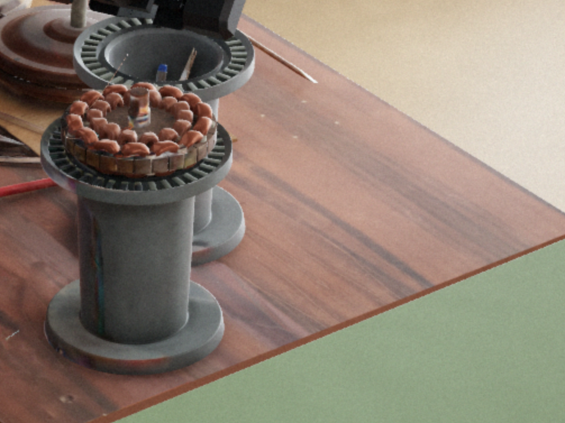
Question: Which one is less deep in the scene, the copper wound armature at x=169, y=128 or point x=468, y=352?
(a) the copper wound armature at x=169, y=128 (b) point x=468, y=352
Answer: b

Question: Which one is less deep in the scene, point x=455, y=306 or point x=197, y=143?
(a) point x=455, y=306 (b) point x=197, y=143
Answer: a

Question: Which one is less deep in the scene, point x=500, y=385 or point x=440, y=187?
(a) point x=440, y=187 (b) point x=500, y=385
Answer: b

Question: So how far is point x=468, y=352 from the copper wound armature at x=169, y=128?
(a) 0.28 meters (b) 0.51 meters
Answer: b

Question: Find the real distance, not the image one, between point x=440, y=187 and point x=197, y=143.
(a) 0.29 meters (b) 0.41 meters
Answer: b

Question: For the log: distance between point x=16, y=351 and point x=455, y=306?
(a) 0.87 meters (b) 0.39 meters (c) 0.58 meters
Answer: c

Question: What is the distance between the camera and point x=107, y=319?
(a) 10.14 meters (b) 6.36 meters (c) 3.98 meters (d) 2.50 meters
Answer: d

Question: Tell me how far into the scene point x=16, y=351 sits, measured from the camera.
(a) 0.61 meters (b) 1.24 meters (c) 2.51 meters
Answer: c

